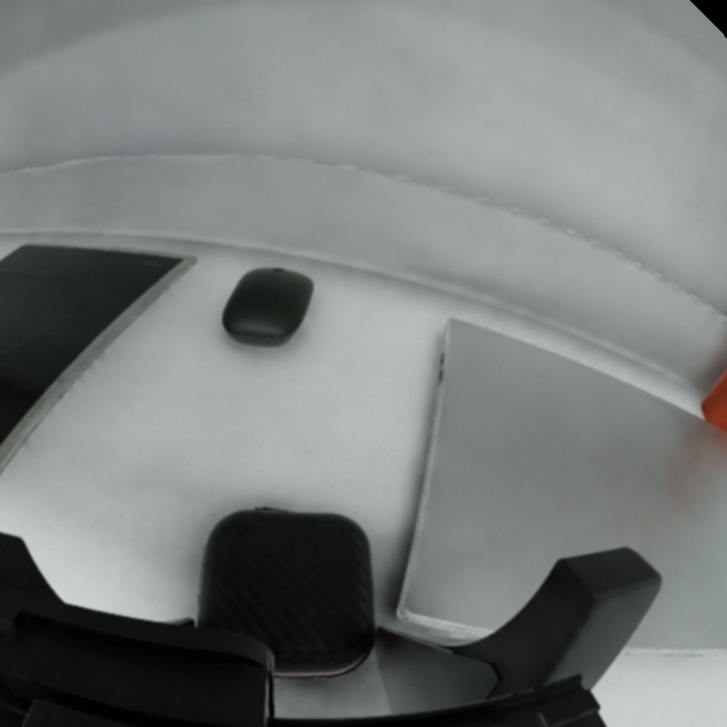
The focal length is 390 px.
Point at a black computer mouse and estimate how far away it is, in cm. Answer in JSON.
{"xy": [276, 317], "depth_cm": 26.2}
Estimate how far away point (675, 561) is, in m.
0.15
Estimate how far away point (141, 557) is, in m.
0.17
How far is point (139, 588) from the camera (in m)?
0.16
